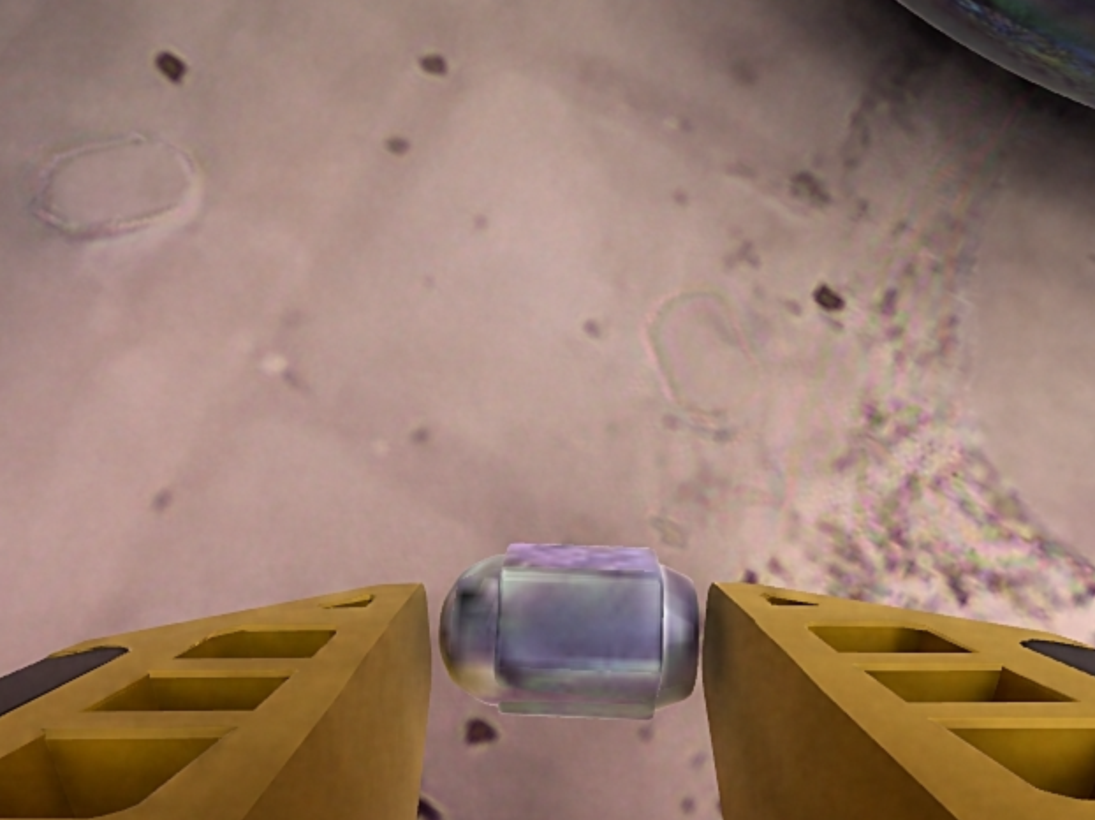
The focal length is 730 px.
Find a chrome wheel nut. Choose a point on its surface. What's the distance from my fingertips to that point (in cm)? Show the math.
Where the fingertips would meet: pixel (567, 615), depth ≈ 9.0 cm
Chrome wheel nut: pixel (532, 644), depth ≈ 7.9 cm
Forward = object depth - fingertip depth = 7.9 - 9.0 = -1.1 cm
Right of the fingertips ≈ -0.4 cm
Down from the fingertips ≈ 0.1 cm
Distance = √(forward² + right² + down²) = √((-1.1)² + (-0.4)² + 0.1²) = 1.2 cm
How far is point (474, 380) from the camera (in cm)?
17.1
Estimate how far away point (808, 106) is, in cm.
17.5
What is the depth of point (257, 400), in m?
0.173
